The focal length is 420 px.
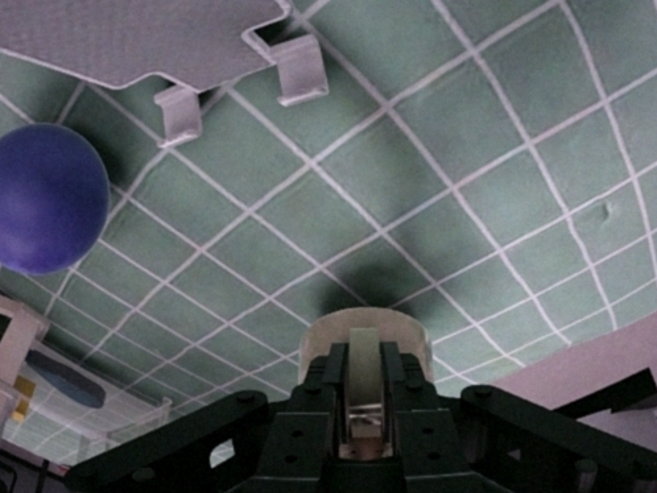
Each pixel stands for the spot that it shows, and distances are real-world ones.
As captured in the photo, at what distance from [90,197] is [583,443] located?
6.77 inches

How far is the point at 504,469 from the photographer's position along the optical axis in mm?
93

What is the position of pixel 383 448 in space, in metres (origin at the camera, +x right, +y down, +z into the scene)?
(0.020, 0.079, 0.149)

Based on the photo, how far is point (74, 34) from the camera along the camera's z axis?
0.08 m

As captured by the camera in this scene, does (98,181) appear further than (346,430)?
Yes

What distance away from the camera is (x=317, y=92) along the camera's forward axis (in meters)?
0.13

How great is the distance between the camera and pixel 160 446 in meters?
0.08

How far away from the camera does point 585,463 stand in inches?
2.54

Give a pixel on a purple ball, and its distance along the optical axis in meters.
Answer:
(31, 215), 0.122 meters

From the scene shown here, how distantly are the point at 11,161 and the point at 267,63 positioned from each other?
0.323 ft

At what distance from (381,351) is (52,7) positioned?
14.0 centimetres

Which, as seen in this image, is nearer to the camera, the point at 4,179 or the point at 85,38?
the point at 85,38

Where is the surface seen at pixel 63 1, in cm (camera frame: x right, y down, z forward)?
(-6.0, -5.5, 7.0)

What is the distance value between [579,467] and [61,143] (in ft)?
0.60

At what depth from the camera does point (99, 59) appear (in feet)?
0.33

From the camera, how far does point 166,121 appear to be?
5.83 inches

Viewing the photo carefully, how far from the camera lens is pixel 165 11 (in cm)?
8.9
